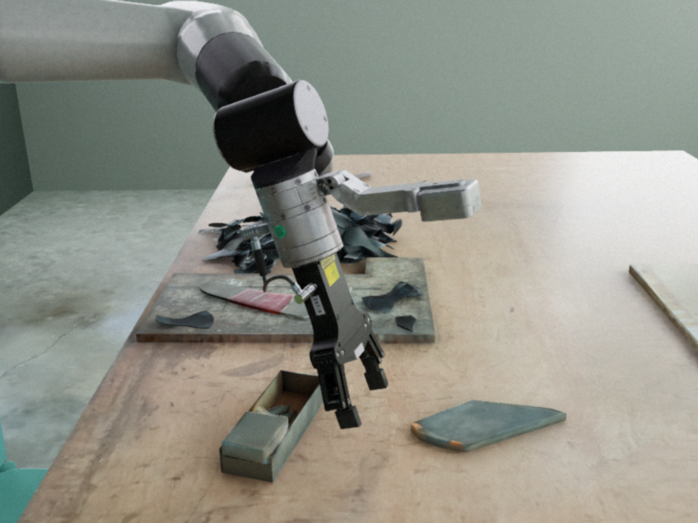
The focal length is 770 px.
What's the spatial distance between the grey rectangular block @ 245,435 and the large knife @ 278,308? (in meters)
0.35
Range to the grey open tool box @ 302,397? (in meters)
0.95
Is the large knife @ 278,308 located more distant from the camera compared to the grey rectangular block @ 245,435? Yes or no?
Yes
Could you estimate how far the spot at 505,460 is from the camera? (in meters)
0.83
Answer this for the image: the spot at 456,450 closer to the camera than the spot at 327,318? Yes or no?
No
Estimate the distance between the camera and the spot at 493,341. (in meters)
1.08
